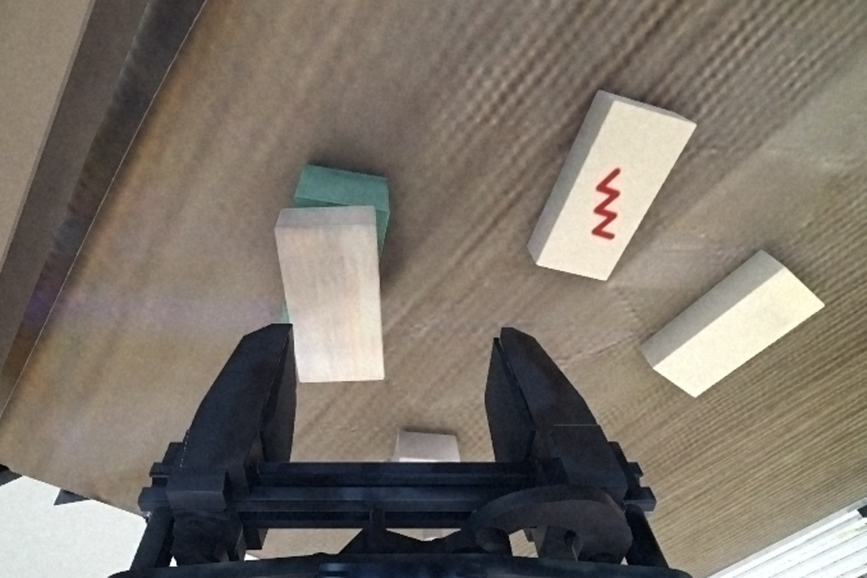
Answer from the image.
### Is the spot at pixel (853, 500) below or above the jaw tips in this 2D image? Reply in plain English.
The spot at pixel (853, 500) appears below the jaw tips in the 2D image.

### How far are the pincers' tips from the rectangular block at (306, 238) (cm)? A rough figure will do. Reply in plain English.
I estimate 4 cm.

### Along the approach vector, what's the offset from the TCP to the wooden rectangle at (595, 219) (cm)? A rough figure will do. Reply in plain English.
It's 6 cm.

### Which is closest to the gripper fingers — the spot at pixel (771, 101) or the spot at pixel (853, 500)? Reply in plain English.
The spot at pixel (771, 101) is the closer one.

